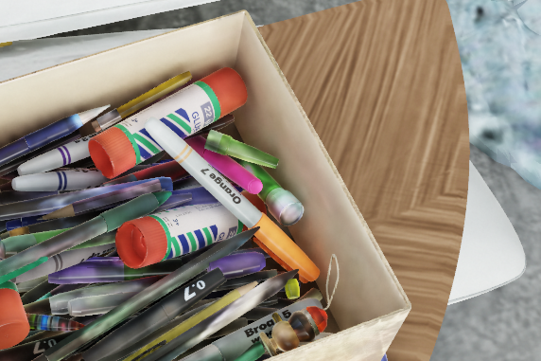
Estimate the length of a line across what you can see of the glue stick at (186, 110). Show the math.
Actual span ≈ 10.3 cm
Edge pixels: (93, 162), (243, 79)
Apparent span = √((243 - 93)² + (162 - 79)²) = 171 px
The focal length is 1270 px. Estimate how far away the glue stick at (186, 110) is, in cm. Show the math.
Depth = focal length · actual span / apparent span = 1270 · 10.3 / 171 = 76.5 cm
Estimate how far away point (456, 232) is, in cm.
78.1
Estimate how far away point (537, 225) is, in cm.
133.6
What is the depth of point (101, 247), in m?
0.71
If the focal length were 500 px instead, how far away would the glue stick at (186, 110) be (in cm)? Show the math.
Depth = focal length · actual span / apparent span = 500 · 10.3 / 171 = 30.1 cm
